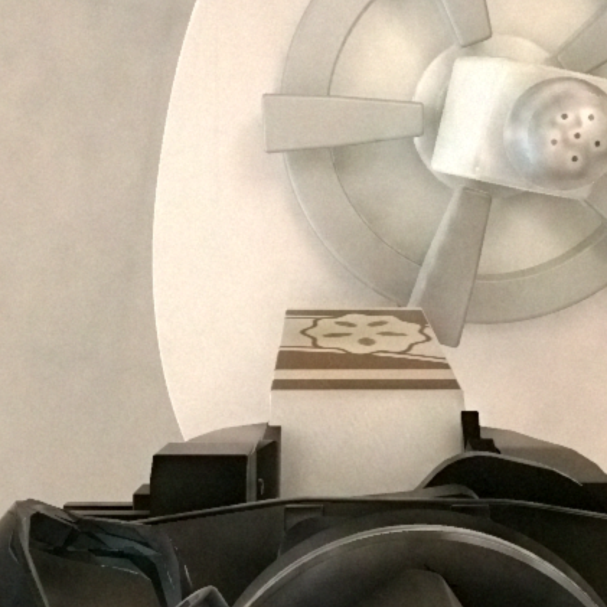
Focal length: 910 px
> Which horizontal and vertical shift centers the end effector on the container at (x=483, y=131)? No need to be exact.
Right: 3 cm, then up: 8 cm.
